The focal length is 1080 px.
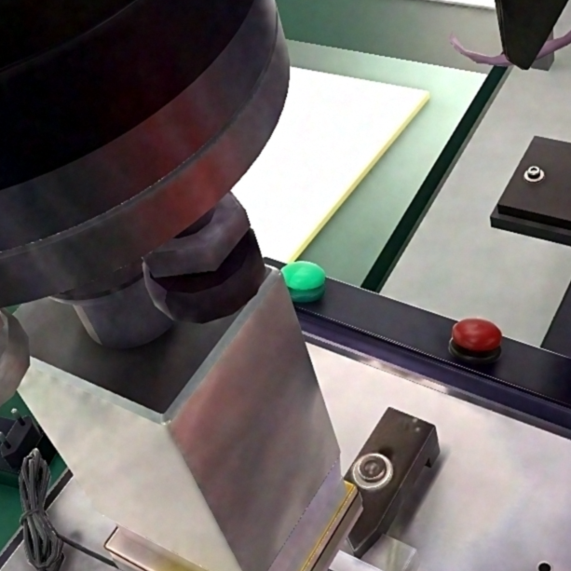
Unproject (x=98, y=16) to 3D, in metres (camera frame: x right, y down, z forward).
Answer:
(-0.035, -0.051, 0.203)

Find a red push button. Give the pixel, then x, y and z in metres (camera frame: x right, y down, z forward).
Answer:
(472, 337), at (0.111, 0.031, 0.639)

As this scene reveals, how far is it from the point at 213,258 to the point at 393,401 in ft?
1.251

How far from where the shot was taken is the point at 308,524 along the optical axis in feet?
1.382

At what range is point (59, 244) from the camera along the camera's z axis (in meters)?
0.231

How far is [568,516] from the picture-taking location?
22.11 inches

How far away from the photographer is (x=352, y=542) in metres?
0.550

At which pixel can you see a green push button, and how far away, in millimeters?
[306,273], 703 millimeters

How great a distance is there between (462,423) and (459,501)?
4.9cm

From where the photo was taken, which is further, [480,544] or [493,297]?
[493,297]

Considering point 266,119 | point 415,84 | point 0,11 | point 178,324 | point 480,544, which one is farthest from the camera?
point 415,84

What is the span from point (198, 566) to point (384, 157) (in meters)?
0.538

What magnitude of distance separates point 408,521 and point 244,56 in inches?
15.35

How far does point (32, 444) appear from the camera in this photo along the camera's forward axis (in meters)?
0.746

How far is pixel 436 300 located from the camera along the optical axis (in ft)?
5.768

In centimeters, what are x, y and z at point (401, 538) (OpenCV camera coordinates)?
(6.2, 13.3, 57.4)

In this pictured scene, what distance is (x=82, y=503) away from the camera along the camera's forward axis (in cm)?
63.2

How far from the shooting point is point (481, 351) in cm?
64.8

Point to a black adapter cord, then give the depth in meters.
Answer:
(44, 537), 0.597 meters
